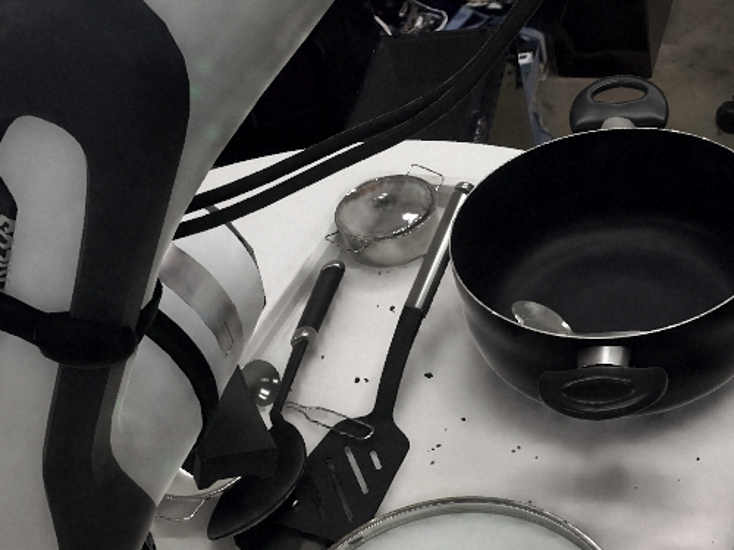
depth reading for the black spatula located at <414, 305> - 86.0 centimeters
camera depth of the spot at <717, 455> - 75.3 centimeters
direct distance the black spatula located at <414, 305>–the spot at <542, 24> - 140.4 centimeters
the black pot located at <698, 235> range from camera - 90.9 centimeters
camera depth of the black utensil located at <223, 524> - 79.5 centimeters
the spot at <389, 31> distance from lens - 220.4 centimeters
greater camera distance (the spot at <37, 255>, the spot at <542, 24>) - the spot at <542, 24>
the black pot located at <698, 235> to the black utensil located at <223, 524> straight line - 45.1 centimeters
